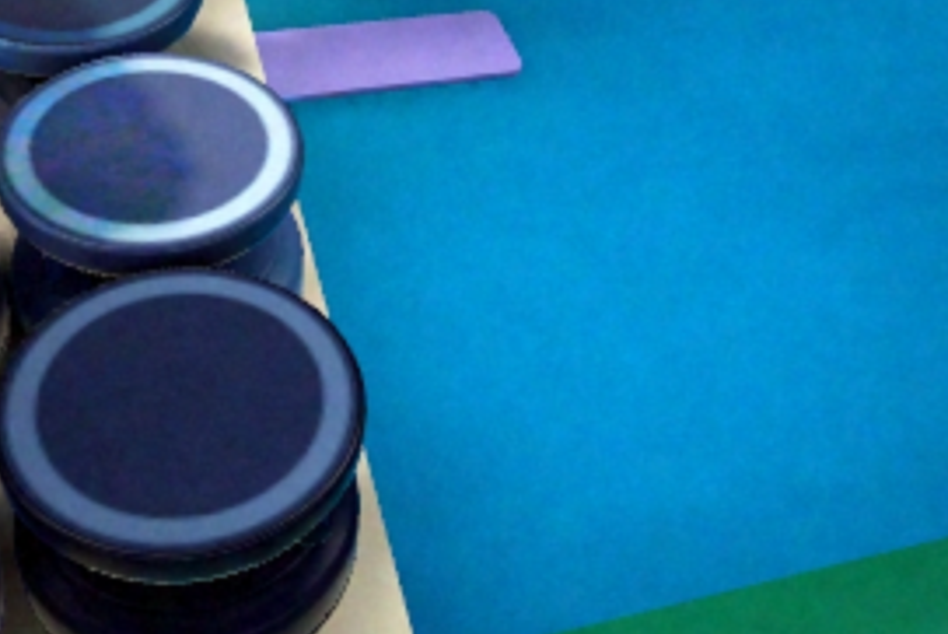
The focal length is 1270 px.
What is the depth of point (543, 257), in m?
0.439
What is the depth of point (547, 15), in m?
0.543
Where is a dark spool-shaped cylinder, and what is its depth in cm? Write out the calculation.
Pixel: (169, 429)
Endpoints: (0, 479), (356, 479)
Span in pixels = 356 - 0 = 356 px
Real span ~ 5.5 cm
Distance from the camera = focal length * real span / span in pixels = 1270 * 5.5 / 356 = 19.6 cm
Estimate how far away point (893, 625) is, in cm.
35.1
